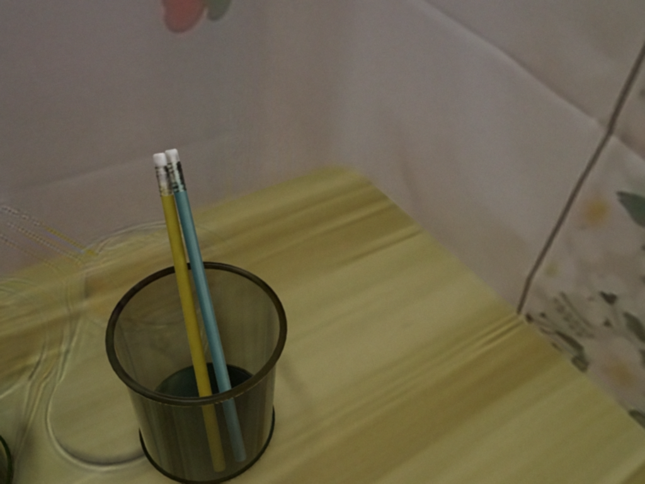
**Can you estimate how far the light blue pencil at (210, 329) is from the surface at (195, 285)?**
Just about 2.7cm.

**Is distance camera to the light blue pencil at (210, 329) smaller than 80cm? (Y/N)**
Y

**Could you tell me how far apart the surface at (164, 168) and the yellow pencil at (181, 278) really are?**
They're about 6.1cm apart.

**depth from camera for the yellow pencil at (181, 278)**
Around 31.5cm.

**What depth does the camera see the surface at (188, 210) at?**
Close to 31.3cm.

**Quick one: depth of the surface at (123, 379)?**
Estimated at 26.9cm.

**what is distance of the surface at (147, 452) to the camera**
Its depth is about 34.2cm.

